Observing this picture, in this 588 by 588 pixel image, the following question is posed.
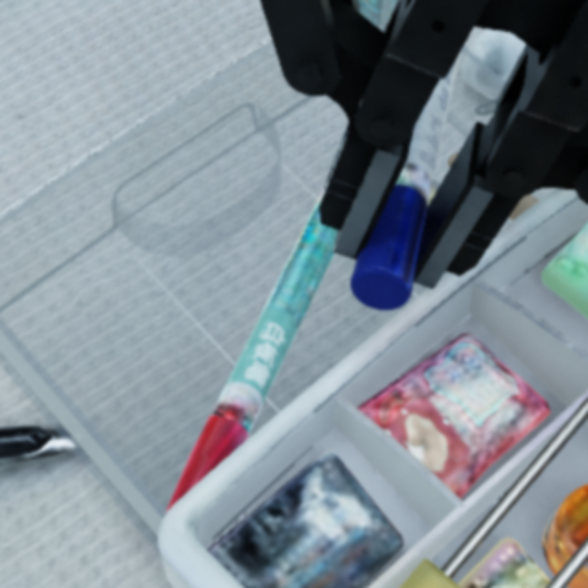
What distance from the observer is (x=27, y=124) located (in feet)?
1.984

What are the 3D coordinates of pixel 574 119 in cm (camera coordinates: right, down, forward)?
(5.5, -3.4, 20.8)

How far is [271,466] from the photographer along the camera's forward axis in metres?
0.303

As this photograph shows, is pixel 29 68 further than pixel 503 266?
Yes

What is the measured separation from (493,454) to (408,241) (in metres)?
0.086

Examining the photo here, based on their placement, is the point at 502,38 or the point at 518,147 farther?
the point at 502,38

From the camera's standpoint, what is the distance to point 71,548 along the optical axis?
491 mm

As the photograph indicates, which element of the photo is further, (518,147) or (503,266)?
(503,266)

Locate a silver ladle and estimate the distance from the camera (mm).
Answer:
[4,454], 499 mm

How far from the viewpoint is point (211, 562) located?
0.890ft

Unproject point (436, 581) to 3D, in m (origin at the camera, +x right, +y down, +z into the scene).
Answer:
(0.038, 0.076, 0.277)

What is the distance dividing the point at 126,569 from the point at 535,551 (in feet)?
0.787

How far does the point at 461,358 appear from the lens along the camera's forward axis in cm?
32.2

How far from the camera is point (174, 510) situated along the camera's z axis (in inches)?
11.20

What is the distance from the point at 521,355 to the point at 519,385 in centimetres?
1.1

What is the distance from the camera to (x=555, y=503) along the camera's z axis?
1.021 ft

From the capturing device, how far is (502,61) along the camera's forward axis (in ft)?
1.914

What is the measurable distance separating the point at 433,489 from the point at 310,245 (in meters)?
0.139
